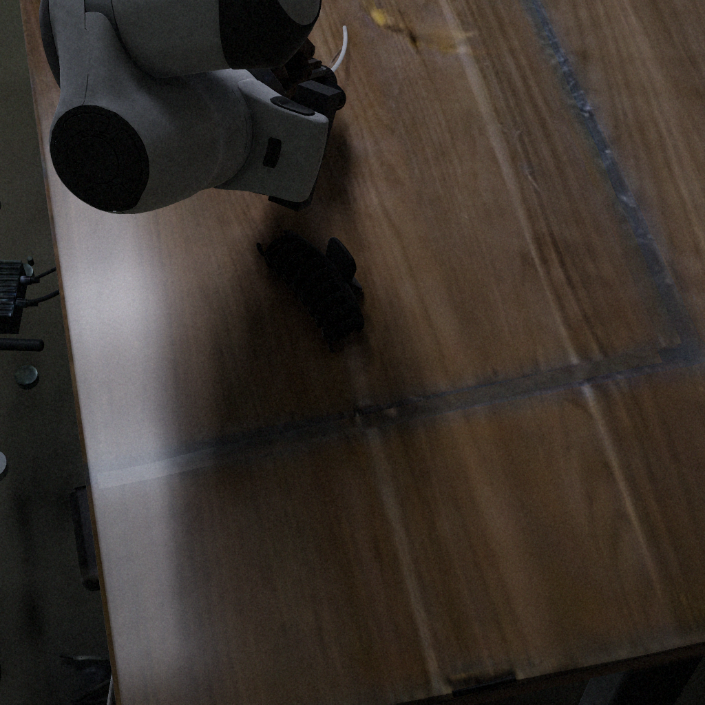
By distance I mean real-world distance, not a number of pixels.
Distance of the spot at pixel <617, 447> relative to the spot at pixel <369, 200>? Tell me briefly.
Somewhere around 12 inches.
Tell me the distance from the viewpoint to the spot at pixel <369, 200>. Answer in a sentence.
The camera is 46 inches from the spot at pixel <369, 200>.
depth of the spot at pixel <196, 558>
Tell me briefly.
Maybe 39 inches.
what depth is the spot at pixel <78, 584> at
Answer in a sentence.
The spot at pixel <78, 584> sits about 76 inches away.
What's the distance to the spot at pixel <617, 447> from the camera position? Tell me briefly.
About 41 inches from the camera.
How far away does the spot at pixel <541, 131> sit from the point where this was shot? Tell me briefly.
48 inches.
